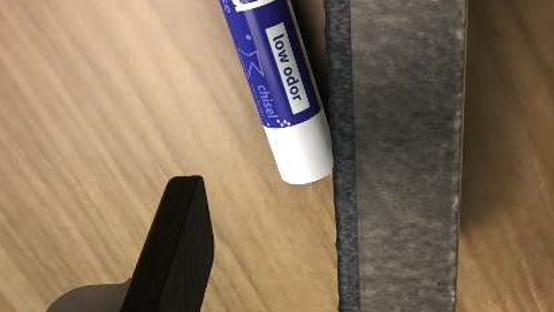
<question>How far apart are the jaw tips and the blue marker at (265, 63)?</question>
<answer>57 millimeters</answer>
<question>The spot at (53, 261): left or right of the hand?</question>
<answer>Left</answer>
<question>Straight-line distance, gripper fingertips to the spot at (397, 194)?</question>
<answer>13 millimeters</answer>
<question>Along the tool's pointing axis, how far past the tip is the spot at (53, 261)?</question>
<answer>49 millimeters</answer>
